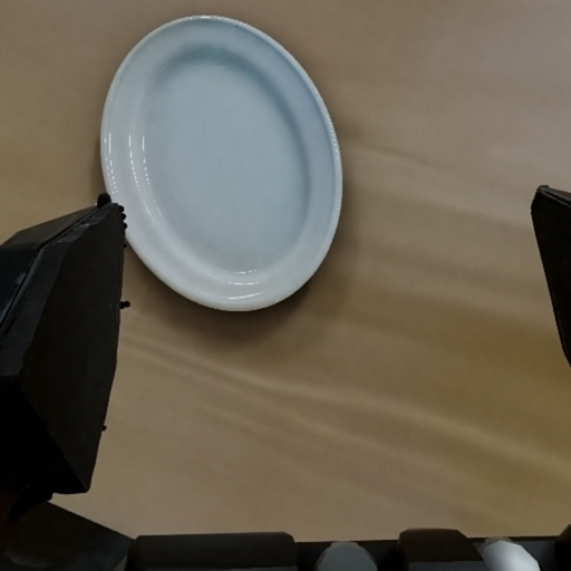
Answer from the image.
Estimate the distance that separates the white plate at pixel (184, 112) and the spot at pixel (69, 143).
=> I get 0.075 m.
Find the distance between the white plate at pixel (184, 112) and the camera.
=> 0.301 m.
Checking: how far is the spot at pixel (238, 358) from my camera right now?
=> Roughly 0.272 m from the viewpoint.
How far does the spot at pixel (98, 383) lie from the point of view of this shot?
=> 0.084 m or so.
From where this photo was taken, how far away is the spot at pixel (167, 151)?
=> 0.297 m, roughly.
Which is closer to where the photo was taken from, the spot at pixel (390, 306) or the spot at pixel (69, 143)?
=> I'd say the spot at pixel (390, 306).
